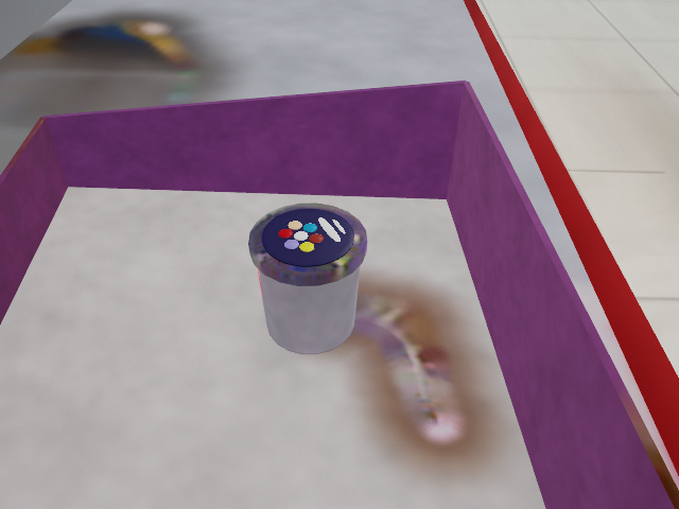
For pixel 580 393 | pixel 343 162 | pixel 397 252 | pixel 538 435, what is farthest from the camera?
pixel 343 162

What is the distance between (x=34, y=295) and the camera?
11.00 inches

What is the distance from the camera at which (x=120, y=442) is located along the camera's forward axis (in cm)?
22.0

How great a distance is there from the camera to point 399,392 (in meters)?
0.238

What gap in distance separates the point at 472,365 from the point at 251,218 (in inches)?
5.79

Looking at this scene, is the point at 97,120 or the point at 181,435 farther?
the point at 97,120

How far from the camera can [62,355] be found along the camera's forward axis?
0.824 ft

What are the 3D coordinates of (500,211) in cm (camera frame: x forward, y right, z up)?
(24.5, 6.7, 1.8)

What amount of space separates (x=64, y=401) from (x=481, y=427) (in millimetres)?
164

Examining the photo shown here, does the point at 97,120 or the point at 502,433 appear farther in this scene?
the point at 97,120

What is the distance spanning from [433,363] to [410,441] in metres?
0.040

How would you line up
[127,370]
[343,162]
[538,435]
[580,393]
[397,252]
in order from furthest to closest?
[343,162], [397,252], [127,370], [538,435], [580,393]

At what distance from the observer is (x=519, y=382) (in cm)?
22.6

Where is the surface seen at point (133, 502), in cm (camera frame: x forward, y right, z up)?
(20.2, -7.1, -8.5)

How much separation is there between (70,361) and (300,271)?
11.0 cm

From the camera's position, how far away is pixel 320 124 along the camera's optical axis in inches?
12.46

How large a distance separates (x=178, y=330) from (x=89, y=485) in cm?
7.5

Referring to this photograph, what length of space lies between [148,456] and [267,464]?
0.044m

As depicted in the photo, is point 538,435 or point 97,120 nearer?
point 538,435

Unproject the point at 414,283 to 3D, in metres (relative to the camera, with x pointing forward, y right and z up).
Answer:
(0.288, 0.037, -0.014)

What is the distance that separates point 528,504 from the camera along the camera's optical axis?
203mm

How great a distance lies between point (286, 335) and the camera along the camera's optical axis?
0.248 m

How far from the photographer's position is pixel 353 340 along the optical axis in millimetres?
259
